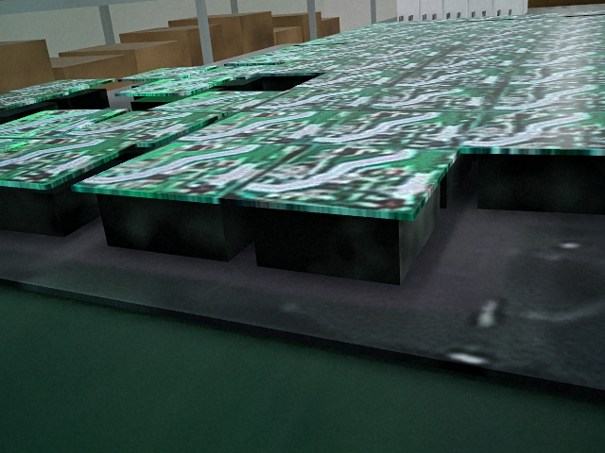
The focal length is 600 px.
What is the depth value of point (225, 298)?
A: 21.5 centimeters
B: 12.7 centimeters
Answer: B
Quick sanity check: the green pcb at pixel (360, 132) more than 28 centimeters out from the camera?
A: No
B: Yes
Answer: A
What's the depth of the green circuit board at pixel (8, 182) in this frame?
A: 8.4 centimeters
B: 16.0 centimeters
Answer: B
